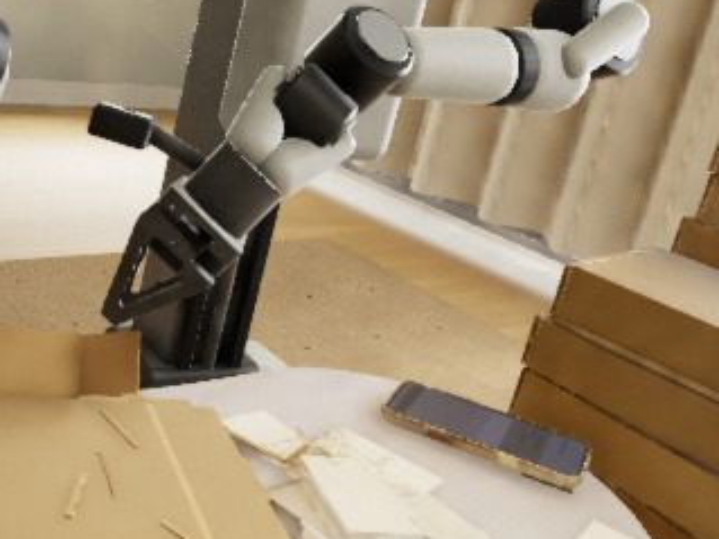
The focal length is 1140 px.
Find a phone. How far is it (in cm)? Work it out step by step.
Position in the image: (548, 461)
Opposite edges: (388, 396), (585, 470)
Size in pixels = sqrt((585 - 388)^2 + (470 - 396)^2) = 210 px
Physical size: about 16.7 cm
Distance = focal length * physical size / size in pixels = 1140 * 16.7 / 210 = 90.7 cm
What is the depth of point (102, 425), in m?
0.802
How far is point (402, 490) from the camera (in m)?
0.812
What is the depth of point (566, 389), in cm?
104.9
